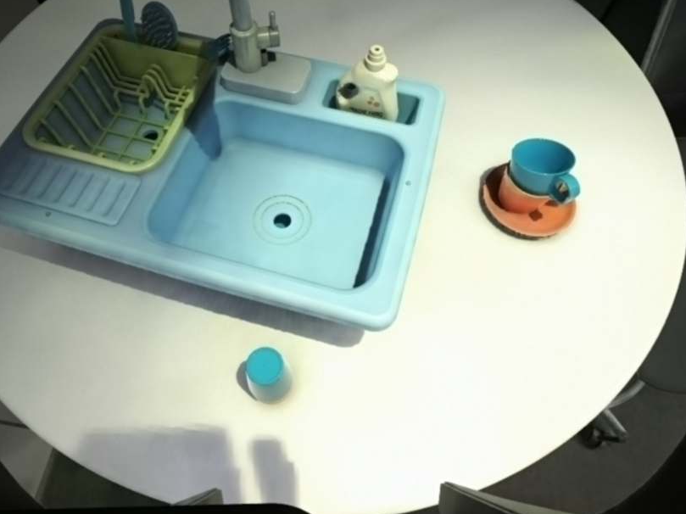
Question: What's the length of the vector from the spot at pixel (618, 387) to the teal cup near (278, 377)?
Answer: 31.8 cm.

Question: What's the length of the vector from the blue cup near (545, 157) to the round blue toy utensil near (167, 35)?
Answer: 41.0 cm.

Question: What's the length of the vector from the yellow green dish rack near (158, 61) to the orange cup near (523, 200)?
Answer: 41.4 cm.

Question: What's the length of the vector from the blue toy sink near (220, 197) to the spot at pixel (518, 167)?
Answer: 30.0 cm.

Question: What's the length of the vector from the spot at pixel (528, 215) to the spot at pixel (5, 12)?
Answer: 120.1 cm.

